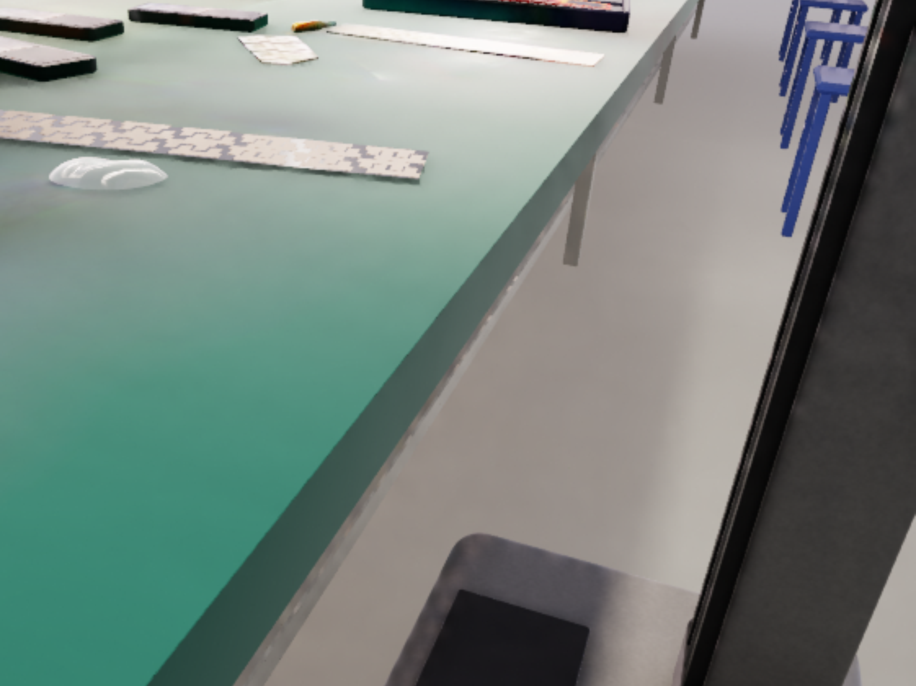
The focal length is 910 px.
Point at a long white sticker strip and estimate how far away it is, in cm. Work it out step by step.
Location: (346, 30)
Endpoints: (333, 27), (598, 61)
Apparent size = sqrt((598 - 333)^2 + (61 - 27)^2) = 267 px
True size: about 26.2 cm
Distance from the camera = focal length * true size / apparent size = 910 * 26.2 / 267 = 89.3 cm
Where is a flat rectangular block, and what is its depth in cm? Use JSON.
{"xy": [13, 54], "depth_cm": 65.2}
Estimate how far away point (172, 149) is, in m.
0.50
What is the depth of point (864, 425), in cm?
62.7
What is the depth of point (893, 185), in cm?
55.5
